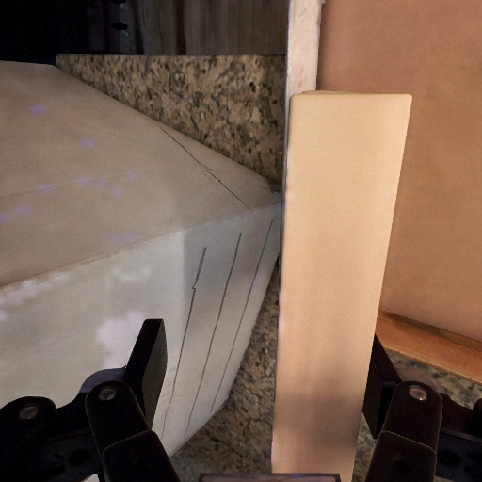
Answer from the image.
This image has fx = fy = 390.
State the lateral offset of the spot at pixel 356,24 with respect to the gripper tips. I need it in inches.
Right: 2.9 in.
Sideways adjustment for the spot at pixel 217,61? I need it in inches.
Left: 1.0 in.
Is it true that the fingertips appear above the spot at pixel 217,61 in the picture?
Nope.
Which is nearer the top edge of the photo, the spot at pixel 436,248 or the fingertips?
The spot at pixel 436,248.
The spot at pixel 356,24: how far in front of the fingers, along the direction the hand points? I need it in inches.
6.7 in.
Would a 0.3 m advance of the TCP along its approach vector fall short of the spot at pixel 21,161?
Nope.
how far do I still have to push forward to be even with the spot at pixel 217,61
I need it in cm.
25.1 cm.
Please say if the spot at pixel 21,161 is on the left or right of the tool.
Left.
